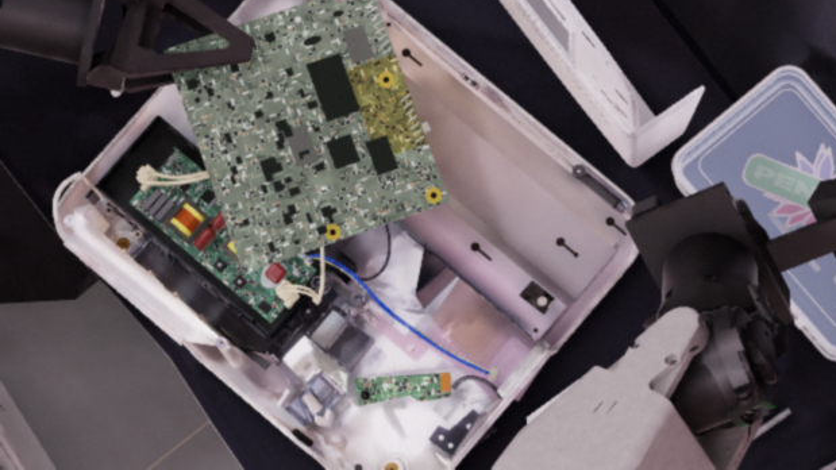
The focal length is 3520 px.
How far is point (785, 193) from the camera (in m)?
2.239
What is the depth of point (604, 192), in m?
2.258
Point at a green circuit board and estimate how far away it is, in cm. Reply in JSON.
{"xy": [292, 115], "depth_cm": 217.5}
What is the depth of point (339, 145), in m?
2.174
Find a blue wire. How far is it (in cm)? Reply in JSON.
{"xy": [380, 303], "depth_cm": 226.2}
